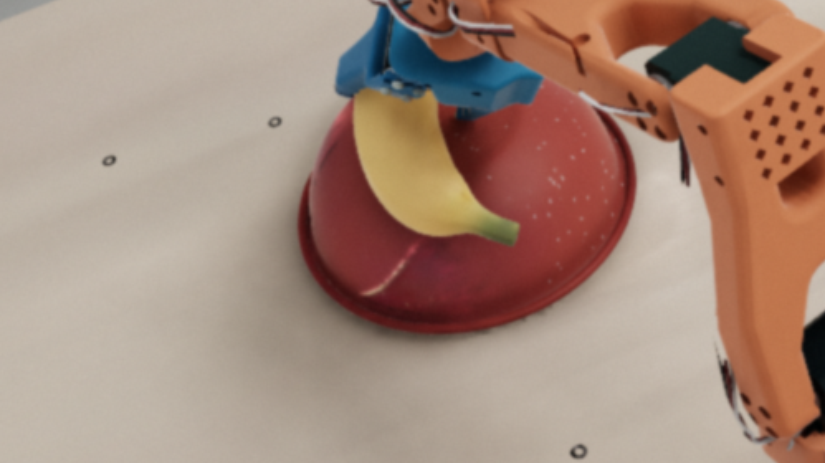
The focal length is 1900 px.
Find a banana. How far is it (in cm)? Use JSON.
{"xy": [429, 189], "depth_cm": 80.8}
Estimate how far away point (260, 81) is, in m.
1.007
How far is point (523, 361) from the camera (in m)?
0.839
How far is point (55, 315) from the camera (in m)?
0.919
